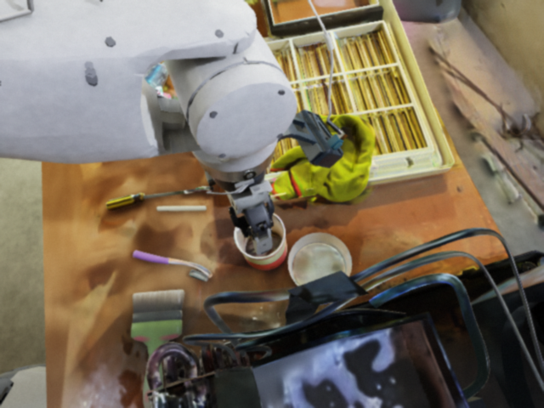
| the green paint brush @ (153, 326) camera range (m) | 0.589 |
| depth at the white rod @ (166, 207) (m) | 0.680 |
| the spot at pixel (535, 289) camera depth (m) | 0.383 |
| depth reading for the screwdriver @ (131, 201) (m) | 0.685 |
